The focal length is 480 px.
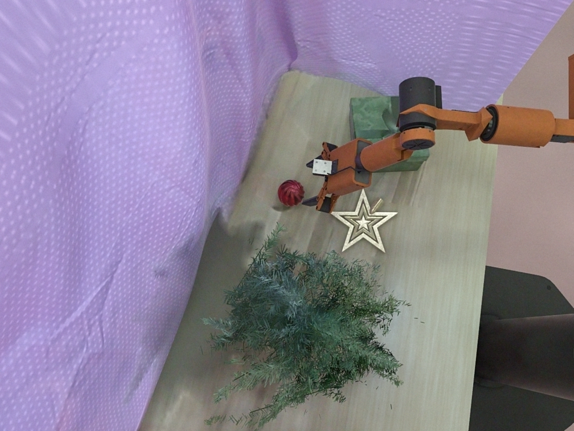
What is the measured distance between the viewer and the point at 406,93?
0.711 metres

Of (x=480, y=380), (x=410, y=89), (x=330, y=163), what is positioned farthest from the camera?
(x=480, y=380)

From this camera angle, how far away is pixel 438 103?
0.725 m

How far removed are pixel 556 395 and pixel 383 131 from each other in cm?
60.3

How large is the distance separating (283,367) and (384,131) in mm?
537

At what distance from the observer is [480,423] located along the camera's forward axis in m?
1.279

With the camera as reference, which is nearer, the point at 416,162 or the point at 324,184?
the point at 324,184

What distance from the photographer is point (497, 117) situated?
71.6cm

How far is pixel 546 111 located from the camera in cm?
72.7

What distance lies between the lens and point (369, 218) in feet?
3.477

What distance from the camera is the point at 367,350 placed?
27.75 inches

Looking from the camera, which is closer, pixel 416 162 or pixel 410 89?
pixel 410 89

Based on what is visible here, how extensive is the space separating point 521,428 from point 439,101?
99.8 centimetres

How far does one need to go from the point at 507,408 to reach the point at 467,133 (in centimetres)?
89.5

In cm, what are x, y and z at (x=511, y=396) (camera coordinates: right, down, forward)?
(60.6, 48.7, 129.2)

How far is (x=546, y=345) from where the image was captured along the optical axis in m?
0.851

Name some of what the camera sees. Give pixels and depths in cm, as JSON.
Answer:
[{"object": "red ornament ball", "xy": [294, 188], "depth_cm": 103.2}, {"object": "star tree topper", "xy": [380, 203], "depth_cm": 105.9}]

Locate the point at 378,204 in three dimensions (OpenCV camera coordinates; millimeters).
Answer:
(203, -23, 1059)
